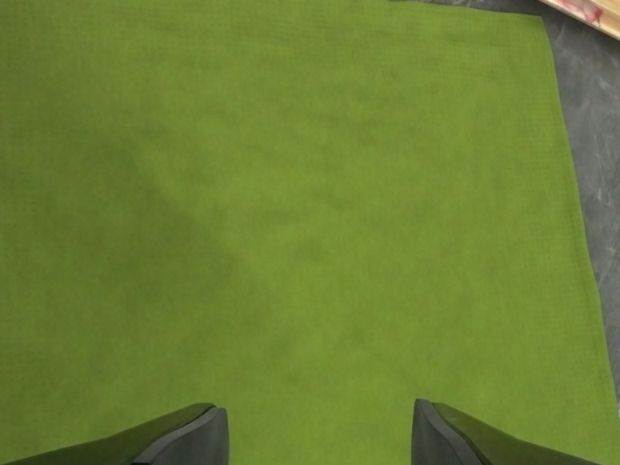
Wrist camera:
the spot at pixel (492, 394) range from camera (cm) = 23.4
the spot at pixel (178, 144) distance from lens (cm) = 20.9
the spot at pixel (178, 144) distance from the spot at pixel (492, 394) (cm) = 11.9
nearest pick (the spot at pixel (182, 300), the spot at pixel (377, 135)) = spot at pixel (182, 300)
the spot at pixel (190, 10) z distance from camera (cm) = 21.9
